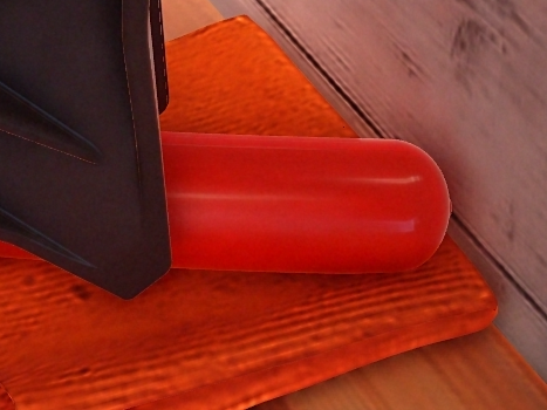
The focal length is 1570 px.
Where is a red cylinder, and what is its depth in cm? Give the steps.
Position in the image: (387, 218)
Opposite edges: (302, 272), (307, 137)
Size in pixels = √((307 - 302)² + (272 - 137)²) = 135 px
Physical size ≈ 2.6 cm
Depth = focal length · physical size / size in pixels = 1570 · 2.6 / 135 = 30.2 cm
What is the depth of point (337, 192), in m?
0.295
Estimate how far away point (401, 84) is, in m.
0.320
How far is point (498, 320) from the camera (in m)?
0.308
